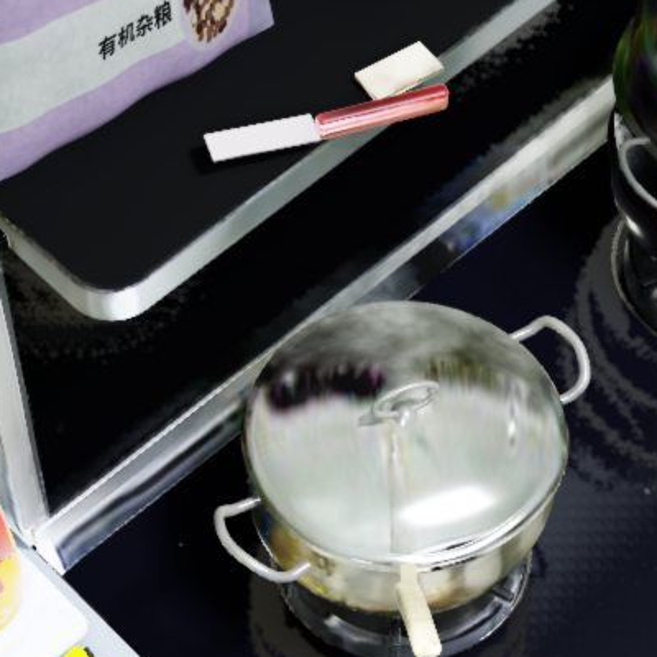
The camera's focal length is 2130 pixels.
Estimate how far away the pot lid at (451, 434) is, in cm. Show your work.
Physical size ≈ 25.3 cm
Edges: (243, 434), (566, 434)
Size in pixels = 566 - 243 = 323 px
Depth = focal length × physical size / size in pixels = 2130 × 25.3 / 323 = 166.8 cm
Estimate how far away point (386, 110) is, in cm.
147.2
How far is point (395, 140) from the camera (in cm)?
180.5
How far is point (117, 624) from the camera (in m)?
1.793
